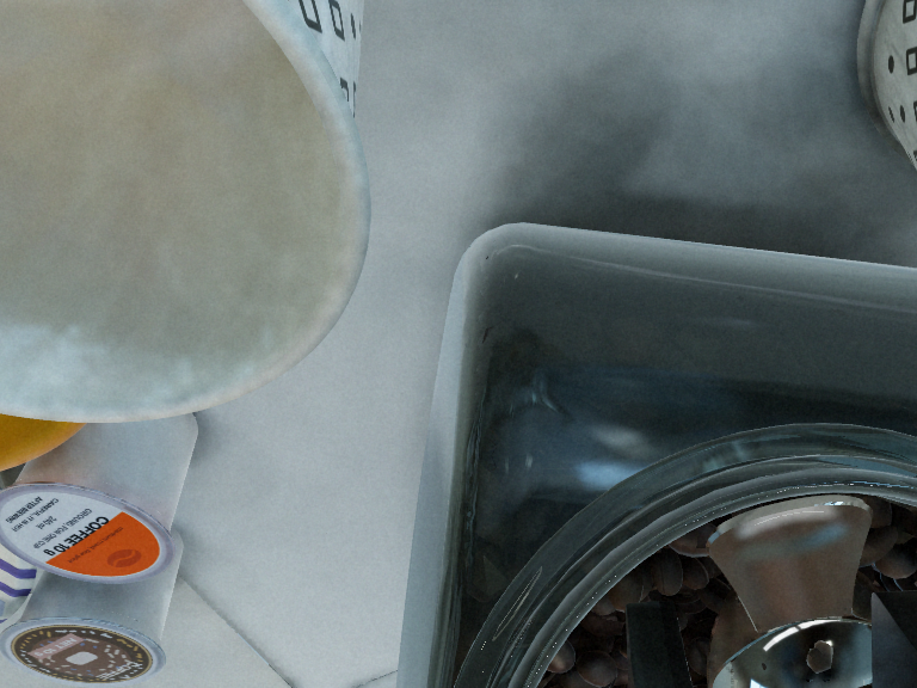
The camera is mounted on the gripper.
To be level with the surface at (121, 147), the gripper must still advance 3.4 cm.
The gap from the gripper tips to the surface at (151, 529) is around 19.5 cm.
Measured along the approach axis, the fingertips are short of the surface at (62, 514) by 12.1 cm.
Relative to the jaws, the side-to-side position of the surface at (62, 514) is 17.0 cm to the left.
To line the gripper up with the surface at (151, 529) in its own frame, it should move 14.8 cm to the left and 2.0 cm down.
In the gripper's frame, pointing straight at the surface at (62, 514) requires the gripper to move down.
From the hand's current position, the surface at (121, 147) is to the left.
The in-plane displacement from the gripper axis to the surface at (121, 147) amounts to 11.1 cm to the left and 8.1 cm up.
